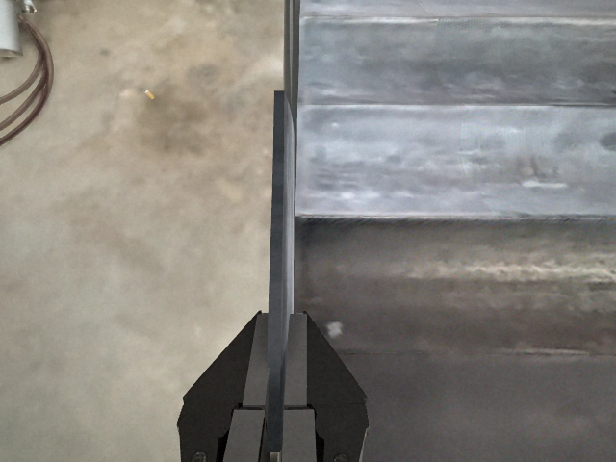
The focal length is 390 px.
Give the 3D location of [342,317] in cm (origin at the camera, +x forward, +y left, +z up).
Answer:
(16.8, -1.5, -3.7)

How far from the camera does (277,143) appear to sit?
0.146 m

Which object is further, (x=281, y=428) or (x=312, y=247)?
(x=312, y=247)

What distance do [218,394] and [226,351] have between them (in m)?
0.015

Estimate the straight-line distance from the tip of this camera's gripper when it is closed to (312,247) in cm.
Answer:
5.2

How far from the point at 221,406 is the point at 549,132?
200 mm

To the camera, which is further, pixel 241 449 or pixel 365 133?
pixel 365 133

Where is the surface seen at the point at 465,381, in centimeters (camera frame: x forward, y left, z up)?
(15.7, -6.3, -6.0)

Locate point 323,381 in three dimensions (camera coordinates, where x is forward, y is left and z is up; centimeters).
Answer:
(11.2, -0.5, -4.3)

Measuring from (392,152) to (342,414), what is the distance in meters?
0.135

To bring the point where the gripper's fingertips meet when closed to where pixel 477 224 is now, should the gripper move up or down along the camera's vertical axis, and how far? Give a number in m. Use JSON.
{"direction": "up", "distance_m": 0.044}

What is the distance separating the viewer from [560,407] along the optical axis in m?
0.156

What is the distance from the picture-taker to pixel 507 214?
17.9 centimetres

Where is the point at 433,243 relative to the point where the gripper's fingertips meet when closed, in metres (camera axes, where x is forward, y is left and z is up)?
(0.037, -0.066, 0.036)

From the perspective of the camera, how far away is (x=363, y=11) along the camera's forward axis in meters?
0.232

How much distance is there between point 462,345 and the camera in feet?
0.523

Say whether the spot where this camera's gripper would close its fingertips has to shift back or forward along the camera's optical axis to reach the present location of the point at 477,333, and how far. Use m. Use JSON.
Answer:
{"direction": "forward", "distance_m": 0.022}

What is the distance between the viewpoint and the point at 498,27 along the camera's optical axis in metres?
0.223

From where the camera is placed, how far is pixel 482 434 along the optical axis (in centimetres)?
15.3

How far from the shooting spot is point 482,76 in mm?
218

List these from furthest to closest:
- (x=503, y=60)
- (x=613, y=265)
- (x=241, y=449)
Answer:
1. (x=503, y=60)
2. (x=613, y=265)
3. (x=241, y=449)

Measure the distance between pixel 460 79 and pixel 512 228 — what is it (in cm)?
9.2

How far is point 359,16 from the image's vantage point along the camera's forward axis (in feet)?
0.734

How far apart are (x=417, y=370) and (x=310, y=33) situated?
18.7 cm

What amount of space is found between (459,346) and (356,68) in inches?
6.11

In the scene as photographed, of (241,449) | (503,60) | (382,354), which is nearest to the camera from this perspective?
(241,449)

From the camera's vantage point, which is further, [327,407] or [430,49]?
[430,49]
